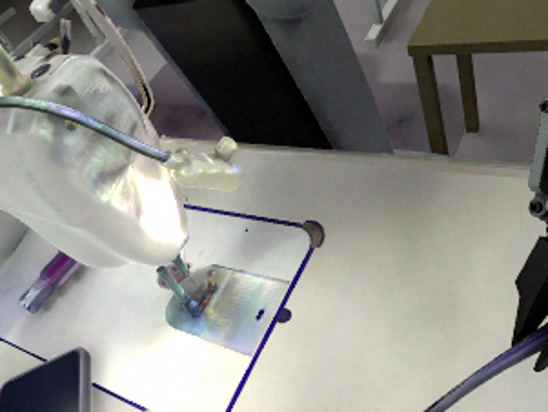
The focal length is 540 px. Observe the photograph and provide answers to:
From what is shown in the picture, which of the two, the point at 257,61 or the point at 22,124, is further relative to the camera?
the point at 257,61

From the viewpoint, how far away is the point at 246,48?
60.9 cm

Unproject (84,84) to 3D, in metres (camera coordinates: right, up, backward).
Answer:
(-0.106, 0.067, -0.291)

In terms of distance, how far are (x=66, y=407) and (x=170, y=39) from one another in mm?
434

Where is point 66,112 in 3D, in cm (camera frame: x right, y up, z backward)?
(-10.6, 4.8, -26.6)

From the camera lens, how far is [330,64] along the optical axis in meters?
0.678

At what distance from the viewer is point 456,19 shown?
112.0 cm

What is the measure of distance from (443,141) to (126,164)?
3.572ft

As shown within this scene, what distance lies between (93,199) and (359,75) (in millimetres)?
530

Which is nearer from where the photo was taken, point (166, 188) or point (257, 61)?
point (166, 188)

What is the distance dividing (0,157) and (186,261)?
218 millimetres

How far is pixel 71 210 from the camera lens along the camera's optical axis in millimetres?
299

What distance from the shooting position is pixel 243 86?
0.680m

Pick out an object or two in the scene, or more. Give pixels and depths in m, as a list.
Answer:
- small purple stick (37, 294): 0.500 m
- wooden stool (547, 0): 1.055 m
- long thin dark strip (485, 374): 0.262 m

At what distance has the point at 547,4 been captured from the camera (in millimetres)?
1047

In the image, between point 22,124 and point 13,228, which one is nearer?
point 22,124

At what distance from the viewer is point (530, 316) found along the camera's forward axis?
10.29 inches

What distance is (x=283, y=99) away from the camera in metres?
0.672
